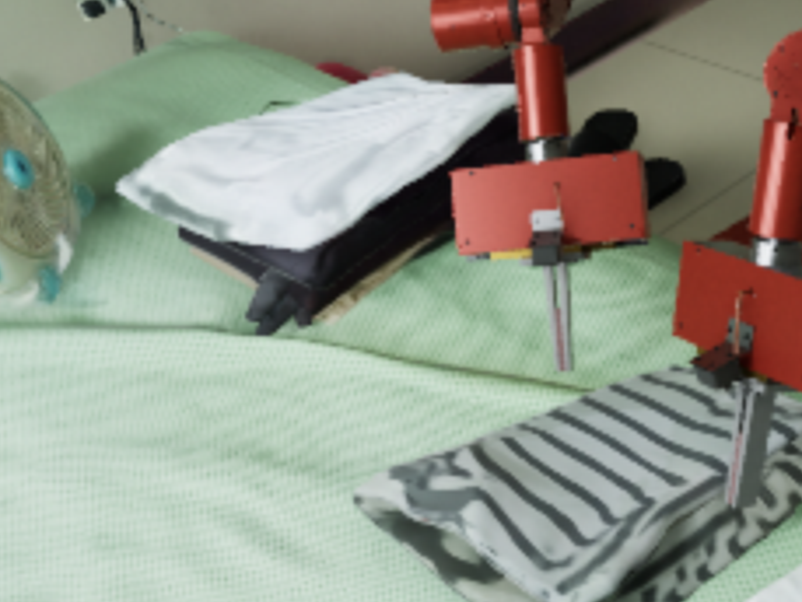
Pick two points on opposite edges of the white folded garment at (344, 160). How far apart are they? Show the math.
Physical span ~ 35.2 cm
Opposite edges: (159, 216), (493, 117)
Apparent span = sqrt((493 - 159)**2 + (216 - 117)**2) = 348 px
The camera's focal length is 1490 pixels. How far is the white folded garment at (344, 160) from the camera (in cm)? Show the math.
Distance from the camera = focal length * physical span / apparent span = 1490 * 35.2 / 348 = 150.7 cm
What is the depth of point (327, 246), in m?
1.445
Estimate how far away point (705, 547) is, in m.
1.108
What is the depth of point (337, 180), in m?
1.462
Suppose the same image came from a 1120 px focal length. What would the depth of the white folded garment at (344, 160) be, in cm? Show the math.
Distance from the camera = focal length * physical span / apparent span = 1120 * 35.2 / 348 = 113.3 cm
